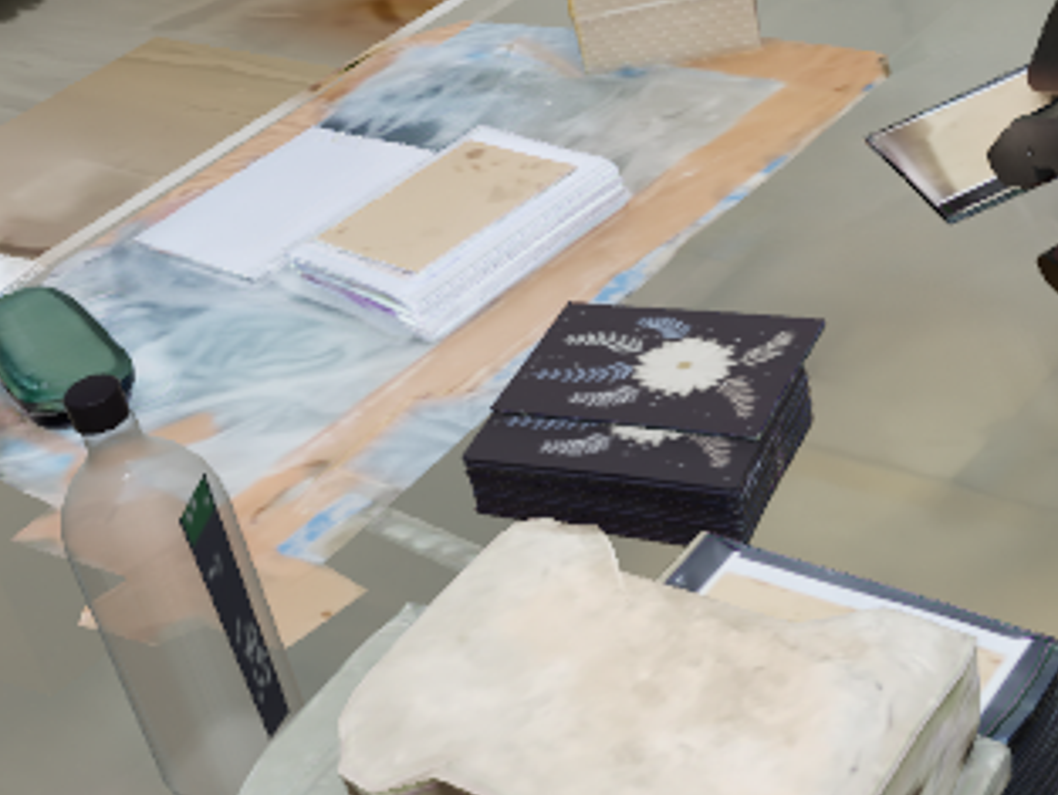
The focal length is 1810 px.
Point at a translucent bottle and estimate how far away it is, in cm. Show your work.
Pixel: (174, 644)
Edge pixels: (104, 643), (260, 576)
Apparent span = sqrt((260 - 104)^2 + (643 - 576)^2) = 170 px
Actual span: about 8.2 cm
Depth = focal length * actual span / apparent span = 1810 * 8.2 / 170 = 87.3 cm
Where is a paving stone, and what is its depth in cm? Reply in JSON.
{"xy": [539, 759], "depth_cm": 61.6}
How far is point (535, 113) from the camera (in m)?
1.562
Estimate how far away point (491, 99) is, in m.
1.608
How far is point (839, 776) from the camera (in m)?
0.577
